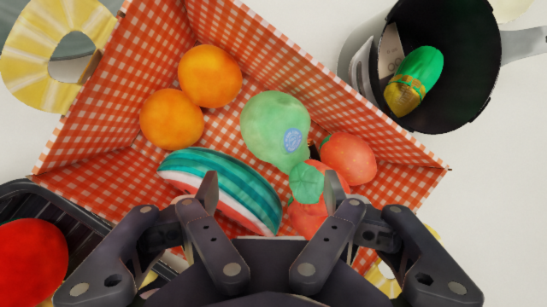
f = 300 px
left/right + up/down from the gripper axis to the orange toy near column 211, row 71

left 2.0 inches; up 2.5 inches

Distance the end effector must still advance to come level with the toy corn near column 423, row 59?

4.1 inches

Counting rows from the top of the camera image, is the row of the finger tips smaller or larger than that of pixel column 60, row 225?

smaller

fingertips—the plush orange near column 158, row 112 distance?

4.7 inches

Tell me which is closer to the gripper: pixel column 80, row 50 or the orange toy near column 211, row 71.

the orange toy near column 211, row 71

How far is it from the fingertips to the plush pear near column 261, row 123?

2.3 inches

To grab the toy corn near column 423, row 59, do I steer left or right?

right

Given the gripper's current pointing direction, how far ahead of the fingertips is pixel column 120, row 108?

2.3 inches

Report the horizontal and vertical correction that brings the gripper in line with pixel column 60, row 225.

left 8.6 inches; down 3.7 inches

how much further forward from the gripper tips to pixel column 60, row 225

3.0 inches

